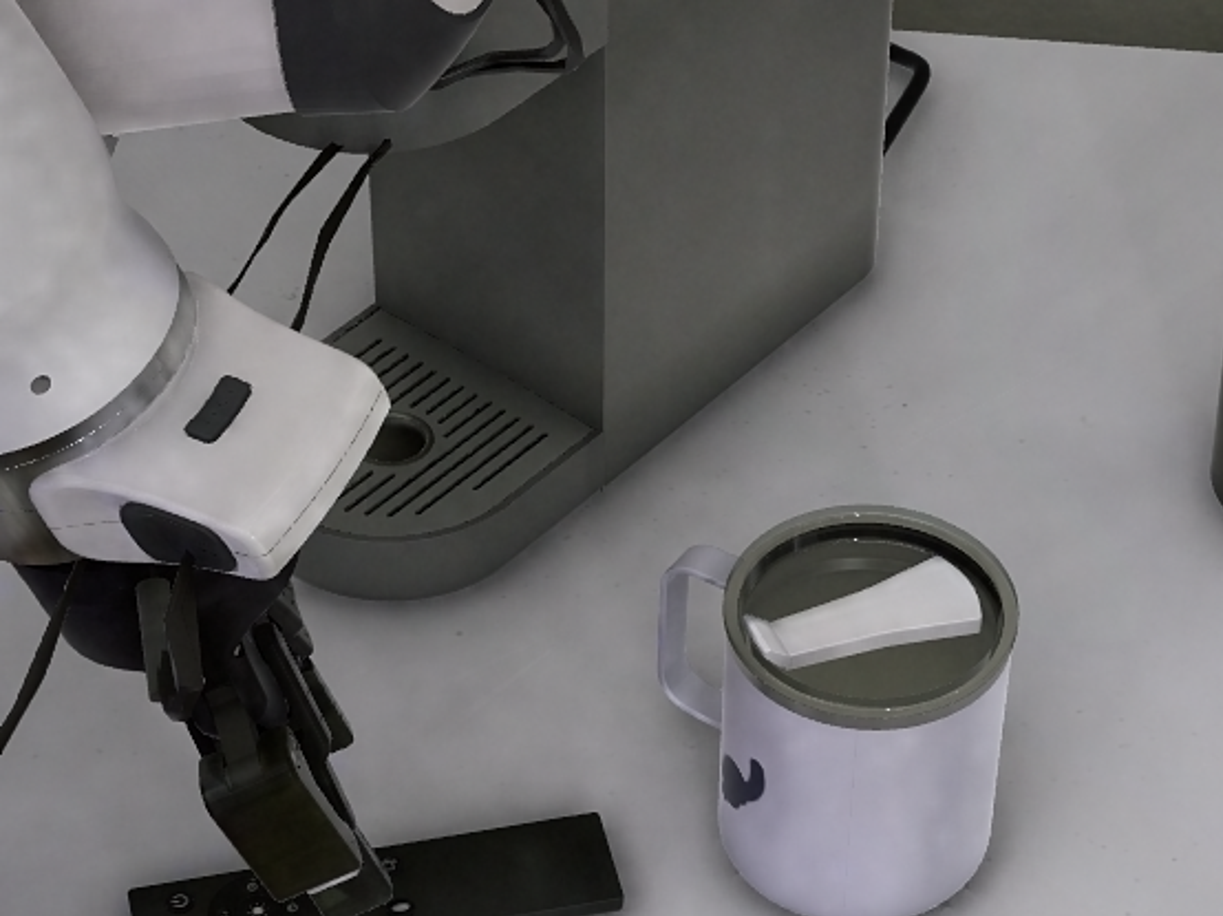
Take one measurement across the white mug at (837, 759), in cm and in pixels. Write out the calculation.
Actual size ≈ 11.5 cm
Endpoints: (668, 698), (993, 816)
Size in the image = √((993 - 668)² + (816 - 698)²) = 346 px
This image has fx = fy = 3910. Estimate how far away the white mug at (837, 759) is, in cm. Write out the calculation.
Distance from the camera = focal length · actual size / size in the image = 3910 · 11.5 / 346 = 130.0 cm
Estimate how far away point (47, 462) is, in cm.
101.3
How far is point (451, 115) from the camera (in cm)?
120.0
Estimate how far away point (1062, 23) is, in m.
1.814
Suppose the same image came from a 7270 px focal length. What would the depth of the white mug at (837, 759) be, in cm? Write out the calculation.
Distance from the camera = focal length · actual size / size in the image = 7270 · 11.5 / 346 = 241.6 cm
